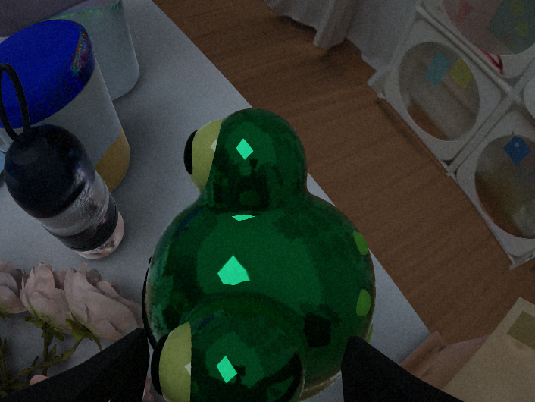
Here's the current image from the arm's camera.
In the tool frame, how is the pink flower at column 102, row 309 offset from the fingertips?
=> left 12.4 centimetres, down 9.3 centimetres and forward 13.6 centimetres
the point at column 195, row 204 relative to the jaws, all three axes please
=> left 2.0 centimetres, up 3.5 centimetres and forward 4.0 centimetres
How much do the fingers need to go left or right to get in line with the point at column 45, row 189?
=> left 15.6 centimetres
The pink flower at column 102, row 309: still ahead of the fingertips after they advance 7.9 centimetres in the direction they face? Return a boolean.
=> true
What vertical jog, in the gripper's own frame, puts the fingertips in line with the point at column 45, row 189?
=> up 1.1 centimetres
